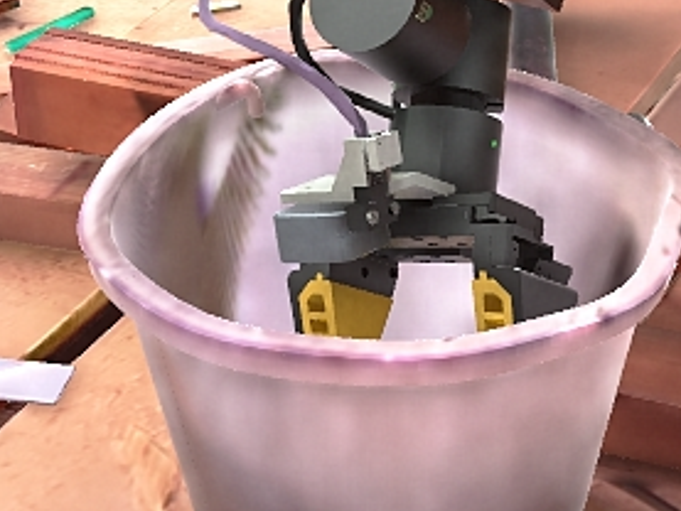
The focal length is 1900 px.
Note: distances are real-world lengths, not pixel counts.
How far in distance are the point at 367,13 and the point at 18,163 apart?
0.476 m

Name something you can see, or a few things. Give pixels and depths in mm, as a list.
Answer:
- flat metal strip (30, 382): 1131 mm

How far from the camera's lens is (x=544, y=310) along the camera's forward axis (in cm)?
90.1

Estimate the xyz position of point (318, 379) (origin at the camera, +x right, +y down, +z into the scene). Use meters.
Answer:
(-0.009, 0.052, 0.793)

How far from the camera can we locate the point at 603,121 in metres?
0.974

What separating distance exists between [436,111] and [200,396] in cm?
18.8

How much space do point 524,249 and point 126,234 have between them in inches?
7.48

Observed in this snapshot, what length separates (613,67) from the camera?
4.788ft

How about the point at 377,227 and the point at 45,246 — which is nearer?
the point at 377,227

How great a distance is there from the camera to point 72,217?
1247mm

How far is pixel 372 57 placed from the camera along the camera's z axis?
0.880 m

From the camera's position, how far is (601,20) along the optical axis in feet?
5.023

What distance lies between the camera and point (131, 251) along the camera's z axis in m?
0.918

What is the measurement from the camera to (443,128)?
36.50 inches

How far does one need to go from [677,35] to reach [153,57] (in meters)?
0.470

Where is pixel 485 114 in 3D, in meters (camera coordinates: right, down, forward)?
(0.071, -0.069, 0.935)
